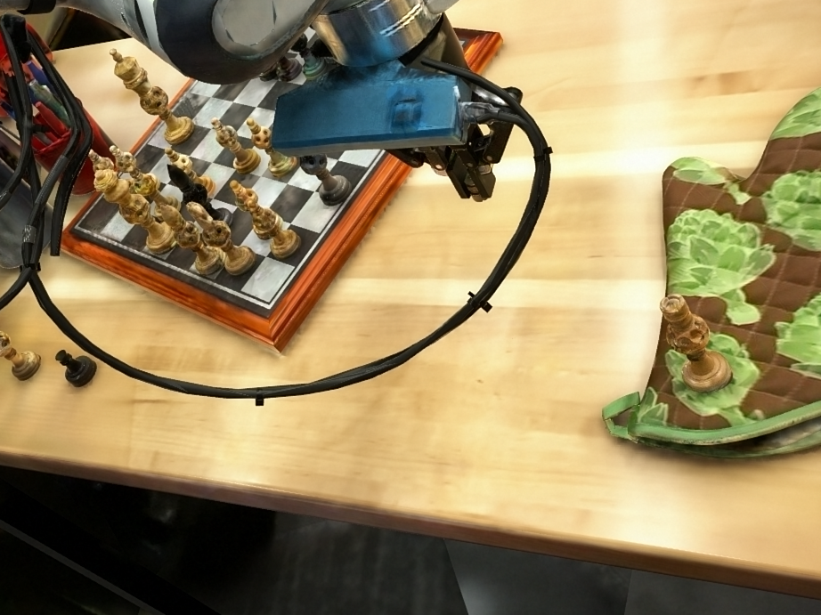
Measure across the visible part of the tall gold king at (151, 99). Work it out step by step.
Physical size: about 11.8 cm
Opposite edges: (113, 58), (187, 139)
Apparent size = sqrt((187 - 113)^2 + (139 - 58)^2) = 110 px
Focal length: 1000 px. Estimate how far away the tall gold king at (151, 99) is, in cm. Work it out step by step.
Depth = focal length * physical size / apparent size = 1000 * 11.8 / 110 = 107.3 cm
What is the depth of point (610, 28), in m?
0.918
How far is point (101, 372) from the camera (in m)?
0.958
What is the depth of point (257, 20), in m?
0.555
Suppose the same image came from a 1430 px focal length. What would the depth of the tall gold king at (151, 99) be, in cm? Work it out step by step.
Depth = focal length * physical size / apparent size = 1430 * 11.8 / 110 = 153.4 cm
